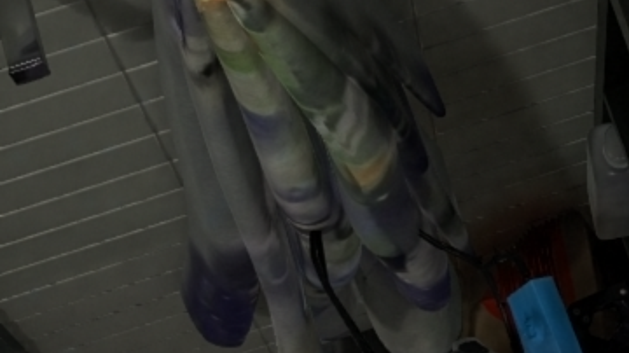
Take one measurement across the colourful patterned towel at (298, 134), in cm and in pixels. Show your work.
Physical span ~ 21.8 cm
Edge pixels: (178, 160), (443, 104)
Span in pixels = sqrt((443 - 178)**2 + (160 - 104)**2) = 271 px
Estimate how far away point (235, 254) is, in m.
2.069
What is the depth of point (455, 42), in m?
1.976
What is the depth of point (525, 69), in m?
2.089
